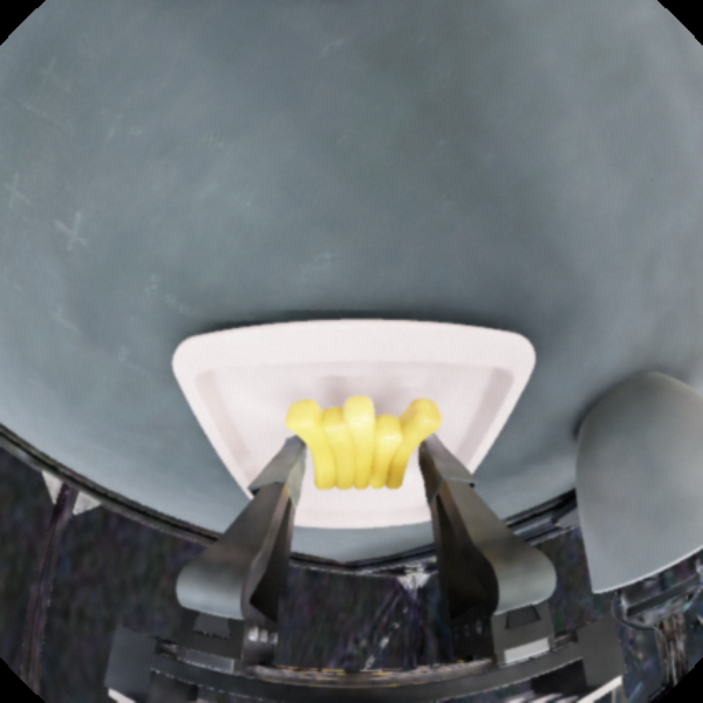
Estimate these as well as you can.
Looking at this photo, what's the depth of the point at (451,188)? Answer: Roughly 3.2 inches.
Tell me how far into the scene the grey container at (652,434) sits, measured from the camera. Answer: Roughly 4.2 inches.
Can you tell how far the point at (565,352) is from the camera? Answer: Roughly 5.0 inches.
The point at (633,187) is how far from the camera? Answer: Roughly 2.8 inches.
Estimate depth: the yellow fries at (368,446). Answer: Roughly 4.7 inches.
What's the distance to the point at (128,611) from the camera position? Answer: Roughly 8.5 inches.
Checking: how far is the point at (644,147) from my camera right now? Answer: Roughly 2.4 inches.
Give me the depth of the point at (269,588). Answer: Roughly 3.7 inches.
